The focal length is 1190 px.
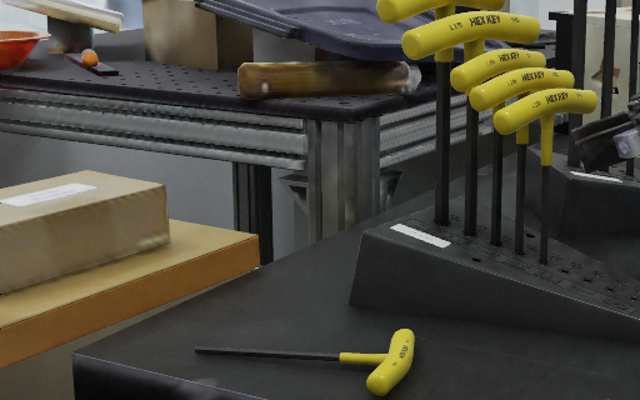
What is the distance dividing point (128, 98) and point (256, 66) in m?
0.171

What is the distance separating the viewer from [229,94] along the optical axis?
117.0 centimetres

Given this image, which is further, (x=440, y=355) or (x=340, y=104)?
(x=340, y=104)

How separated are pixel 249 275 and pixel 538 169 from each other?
0.986 ft

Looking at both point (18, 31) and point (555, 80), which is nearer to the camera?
point (555, 80)

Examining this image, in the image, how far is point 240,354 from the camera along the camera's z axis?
0.699 meters

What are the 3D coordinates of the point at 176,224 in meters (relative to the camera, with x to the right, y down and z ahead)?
(-0.110, 0.019, 0.915)

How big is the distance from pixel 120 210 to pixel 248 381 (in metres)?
0.200

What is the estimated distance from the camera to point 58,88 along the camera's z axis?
1283mm

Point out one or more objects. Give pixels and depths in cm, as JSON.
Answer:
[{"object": "brown cardboard box", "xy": [43, 225], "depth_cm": 76.4}, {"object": "largest yellow wrench", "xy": [441, 216], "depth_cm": 82.2}]

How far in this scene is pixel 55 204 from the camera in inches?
31.20

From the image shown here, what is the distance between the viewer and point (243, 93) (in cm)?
113.2

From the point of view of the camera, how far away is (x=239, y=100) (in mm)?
1148

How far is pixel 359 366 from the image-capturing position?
68.7cm

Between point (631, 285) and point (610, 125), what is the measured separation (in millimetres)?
105

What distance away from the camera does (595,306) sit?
73.0 cm

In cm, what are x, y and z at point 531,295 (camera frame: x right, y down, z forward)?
(13.3, 6.0, 74.5)

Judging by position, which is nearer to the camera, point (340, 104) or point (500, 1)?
point (500, 1)
